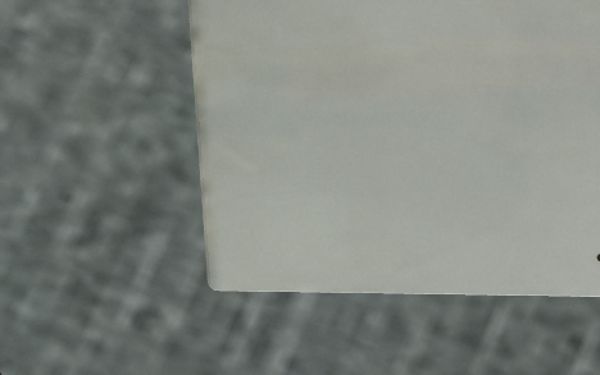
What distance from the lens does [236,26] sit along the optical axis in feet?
1.840

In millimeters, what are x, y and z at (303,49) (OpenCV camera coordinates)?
(0, -15, 566)

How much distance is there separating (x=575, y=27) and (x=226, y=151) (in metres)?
0.051

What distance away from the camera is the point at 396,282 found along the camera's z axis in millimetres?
620

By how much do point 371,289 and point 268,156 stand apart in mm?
38

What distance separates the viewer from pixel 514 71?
56.9cm

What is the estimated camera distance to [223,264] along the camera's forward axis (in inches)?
24.28

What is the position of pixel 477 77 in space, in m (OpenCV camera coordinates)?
(0.020, -0.012, 0.571)

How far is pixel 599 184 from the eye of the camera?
594 millimetres

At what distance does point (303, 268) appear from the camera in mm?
617

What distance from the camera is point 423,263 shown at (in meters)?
0.615

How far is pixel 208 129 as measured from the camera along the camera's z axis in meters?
0.584

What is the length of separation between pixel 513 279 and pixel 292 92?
5.6cm

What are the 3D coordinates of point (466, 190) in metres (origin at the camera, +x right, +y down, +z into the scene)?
(0.020, 0.000, 0.597)

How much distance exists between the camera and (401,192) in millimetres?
598
